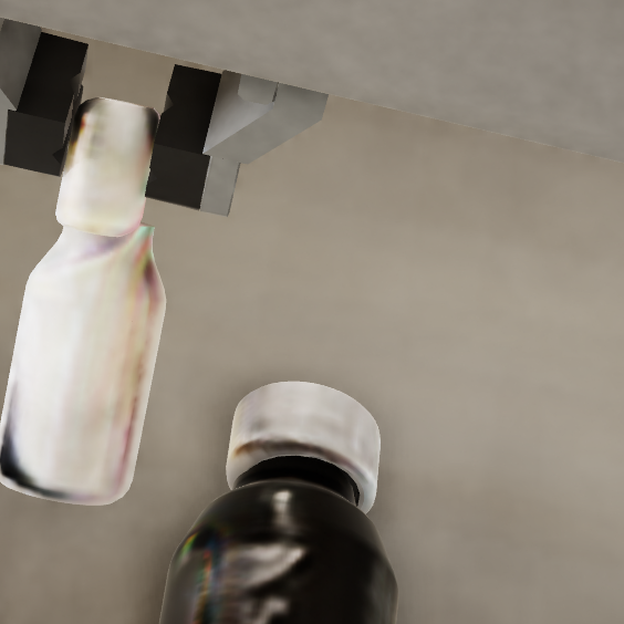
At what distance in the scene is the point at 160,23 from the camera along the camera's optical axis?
31.9 centimetres

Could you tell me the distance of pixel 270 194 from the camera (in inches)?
20.40

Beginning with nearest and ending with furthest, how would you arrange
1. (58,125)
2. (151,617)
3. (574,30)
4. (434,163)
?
(574,30), (58,125), (151,617), (434,163)

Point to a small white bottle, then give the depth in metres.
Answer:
[96, 402], 0.371 metres

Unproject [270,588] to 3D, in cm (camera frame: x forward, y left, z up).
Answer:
(40.9, 0.8, -5.1)

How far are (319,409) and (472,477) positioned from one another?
2.01 inches

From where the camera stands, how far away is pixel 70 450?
1.216 feet

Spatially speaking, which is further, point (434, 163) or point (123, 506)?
point (434, 163)

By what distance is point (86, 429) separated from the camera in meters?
0.371

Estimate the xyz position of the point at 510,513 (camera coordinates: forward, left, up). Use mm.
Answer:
(477, -43, -44)

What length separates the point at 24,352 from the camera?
1.222 feet

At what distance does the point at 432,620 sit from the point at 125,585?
0.210 ft

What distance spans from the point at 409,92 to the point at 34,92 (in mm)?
70

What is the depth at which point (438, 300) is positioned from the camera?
50.8cm

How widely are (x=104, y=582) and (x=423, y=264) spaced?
0.375 feet

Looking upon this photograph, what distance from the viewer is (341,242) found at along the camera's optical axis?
51.3 centimetres

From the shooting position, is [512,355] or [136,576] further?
[512,355]

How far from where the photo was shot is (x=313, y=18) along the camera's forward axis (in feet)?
1.027
